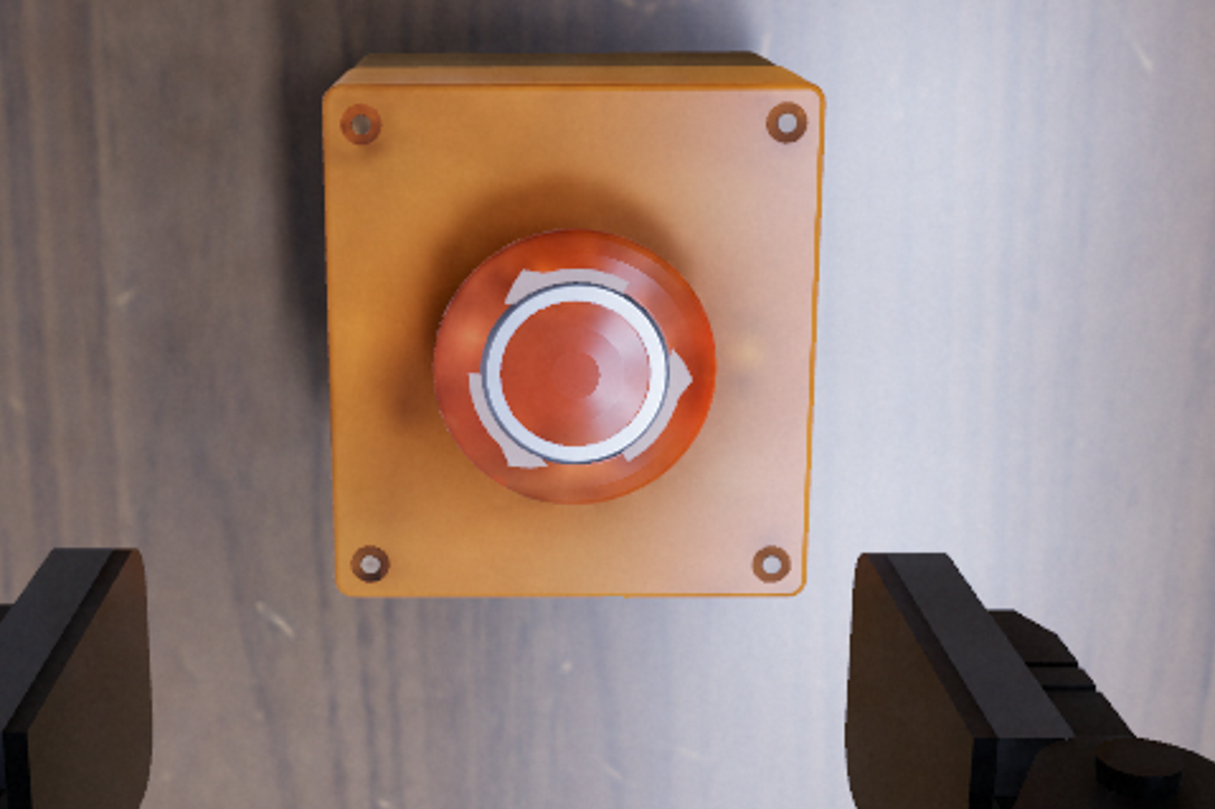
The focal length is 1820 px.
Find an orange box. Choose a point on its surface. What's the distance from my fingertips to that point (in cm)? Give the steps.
Where the fingertips would meet: at (498, 666), depth ~ 15.2 cm
Orange box: at (503, 206), depth ~ 25.7 cm
Forward = object depth - fingertip depth = 25.7 - 15.2 = 10.5 cm
Right of the fingertips ~ 0.2 cm
Down from the fingertips ~ -4.8 cm
Straight-line distance = sqrt(forward**2 + right**2 + down**2) = sqrt(10.5**2 + 0.2**2 + (-4.8)**2) = 11.5 cm
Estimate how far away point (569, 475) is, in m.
0.253
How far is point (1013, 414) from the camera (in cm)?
32.9
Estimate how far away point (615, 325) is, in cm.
24.6
